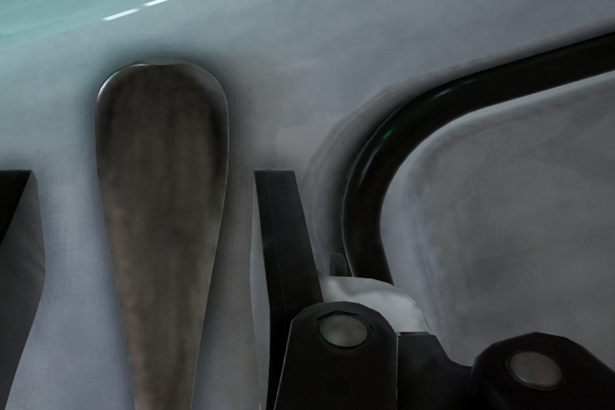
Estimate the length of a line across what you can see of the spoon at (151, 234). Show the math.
Actual size: about 2.0 cm
Edge pixels: (107, 234), (218, 234)
Apparent size = 218 - 107 = 111 px
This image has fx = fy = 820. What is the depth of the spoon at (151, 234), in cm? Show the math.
Depth = focal length * actual size / apparent size = 820 * 2.0 / 111 = 14.8 cm
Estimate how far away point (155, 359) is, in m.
0.154
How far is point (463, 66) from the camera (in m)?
0.138
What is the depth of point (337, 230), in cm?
15.8
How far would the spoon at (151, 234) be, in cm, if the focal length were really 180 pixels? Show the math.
Depth = focal length * actual size / apparent size = 180 * 2.0 / 111 = 3.2 cm
